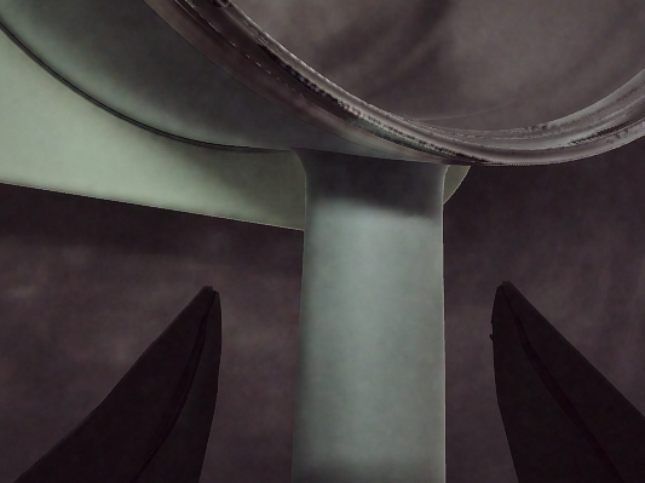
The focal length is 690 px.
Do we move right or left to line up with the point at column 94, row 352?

The answer is left.

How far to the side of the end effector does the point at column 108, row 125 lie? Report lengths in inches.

2.2in to the left, more or less.

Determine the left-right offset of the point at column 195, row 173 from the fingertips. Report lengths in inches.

Estimate: 1.5in to the left.

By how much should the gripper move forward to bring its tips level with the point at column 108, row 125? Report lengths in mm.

Looks like 44mm.

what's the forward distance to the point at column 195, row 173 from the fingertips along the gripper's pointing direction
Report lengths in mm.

I'd say 48mm.

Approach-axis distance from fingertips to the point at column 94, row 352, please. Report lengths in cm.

5.5cm more.

